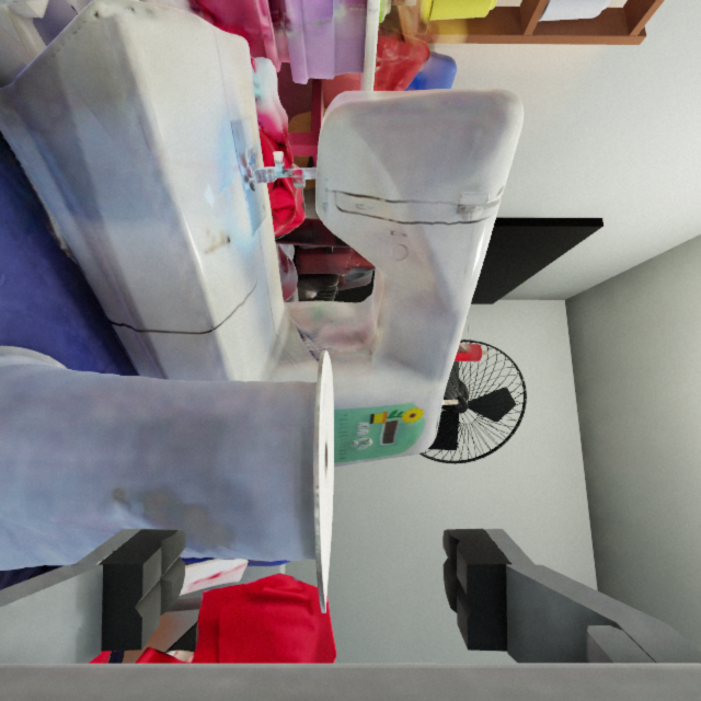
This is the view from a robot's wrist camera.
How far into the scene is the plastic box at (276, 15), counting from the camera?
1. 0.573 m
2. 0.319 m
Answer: 2
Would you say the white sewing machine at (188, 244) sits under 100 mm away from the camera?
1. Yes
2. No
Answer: 2
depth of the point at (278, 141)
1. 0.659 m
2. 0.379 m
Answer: 2
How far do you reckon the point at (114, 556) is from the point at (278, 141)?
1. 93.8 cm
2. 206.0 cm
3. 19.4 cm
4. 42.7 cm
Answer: 4
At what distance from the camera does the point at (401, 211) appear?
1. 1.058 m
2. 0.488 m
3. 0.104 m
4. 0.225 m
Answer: 4
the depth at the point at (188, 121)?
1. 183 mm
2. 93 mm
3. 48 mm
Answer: 1
